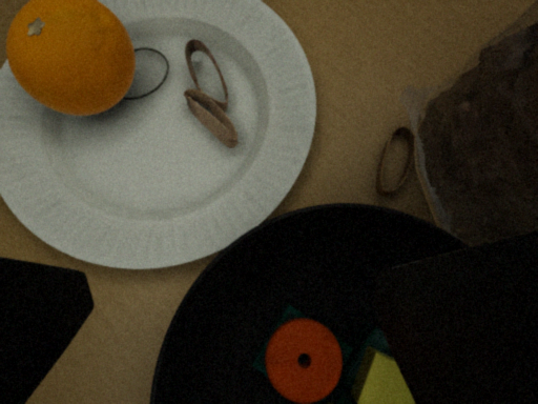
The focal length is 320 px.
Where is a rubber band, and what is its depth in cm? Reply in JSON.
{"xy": [381, 193], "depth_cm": 22.3}
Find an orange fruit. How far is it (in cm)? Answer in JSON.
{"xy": [49, 40], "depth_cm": 18.4}
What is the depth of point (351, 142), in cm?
23.9
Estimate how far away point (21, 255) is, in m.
0.216
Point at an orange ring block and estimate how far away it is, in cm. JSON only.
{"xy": [307, 389], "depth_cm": 15.6}
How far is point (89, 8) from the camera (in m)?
0.193
